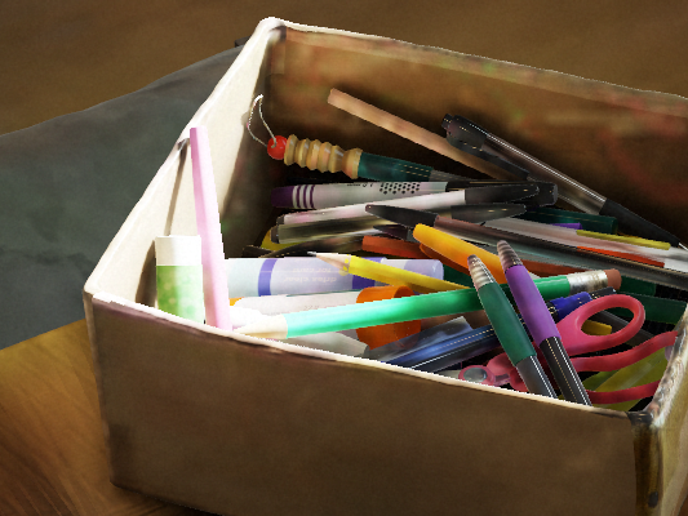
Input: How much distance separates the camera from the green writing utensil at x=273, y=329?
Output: roughly 40.5 inches
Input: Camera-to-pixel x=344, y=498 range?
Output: roughly 40.8 inches
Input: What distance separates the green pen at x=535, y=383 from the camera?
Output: roughly 41.0 inches
